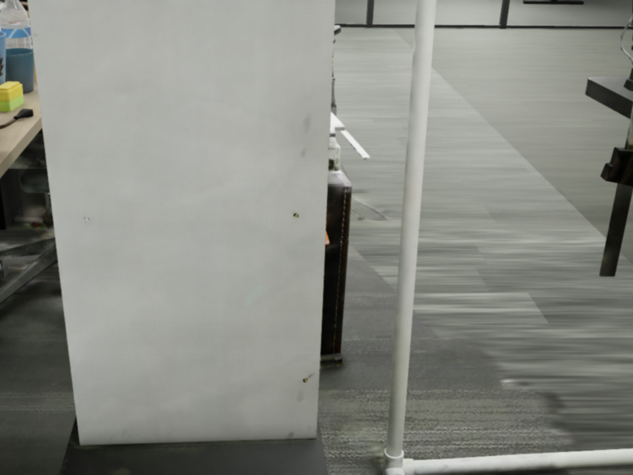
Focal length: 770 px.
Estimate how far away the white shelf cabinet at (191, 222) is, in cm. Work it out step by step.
Actual span ≈ 29.5 cm
Opposite edges: (53, 222), (326, 222)
Span in pixels = 326 - 53 = 273 px
Distance from the camera = focal length · actual span / span in pixels = 770 · 29.5 / 273 = 83.2 cm
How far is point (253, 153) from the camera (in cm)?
80.5
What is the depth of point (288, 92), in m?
0.780
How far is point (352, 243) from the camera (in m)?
2.664
